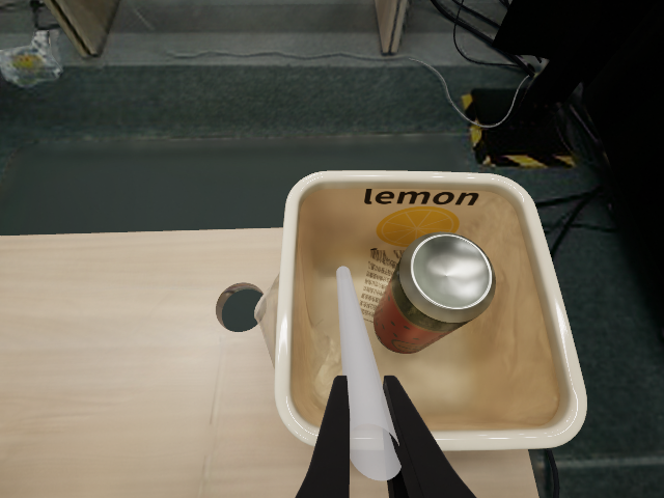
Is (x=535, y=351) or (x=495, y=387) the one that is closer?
(x=535, y=351)

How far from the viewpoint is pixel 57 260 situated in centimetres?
35.8

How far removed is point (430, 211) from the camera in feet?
0.85

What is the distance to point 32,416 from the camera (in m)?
0.30

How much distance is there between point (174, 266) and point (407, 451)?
33.8 cm

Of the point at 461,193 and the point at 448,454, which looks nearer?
the point at 461,193

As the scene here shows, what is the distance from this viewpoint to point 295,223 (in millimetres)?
208

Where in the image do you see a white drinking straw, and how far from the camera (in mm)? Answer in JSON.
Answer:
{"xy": [369, 433], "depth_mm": 94}

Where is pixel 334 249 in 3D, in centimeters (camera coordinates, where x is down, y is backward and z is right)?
(0.0, -31.4, 0.2)

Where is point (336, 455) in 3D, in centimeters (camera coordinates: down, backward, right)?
(4.1, -6.8, 0.1)

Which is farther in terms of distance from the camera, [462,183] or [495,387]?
[495,387]

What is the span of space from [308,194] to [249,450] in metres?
0.22

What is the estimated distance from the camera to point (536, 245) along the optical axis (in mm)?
207

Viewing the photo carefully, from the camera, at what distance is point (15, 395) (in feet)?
1.00

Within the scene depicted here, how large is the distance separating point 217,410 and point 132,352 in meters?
0.10

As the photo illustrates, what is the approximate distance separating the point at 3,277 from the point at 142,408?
0.672ft

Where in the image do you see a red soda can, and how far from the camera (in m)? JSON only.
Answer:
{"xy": [454, 277], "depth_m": 0.203}

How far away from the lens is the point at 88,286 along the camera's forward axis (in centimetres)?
34.7

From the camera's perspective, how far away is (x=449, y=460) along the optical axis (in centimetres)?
28.9
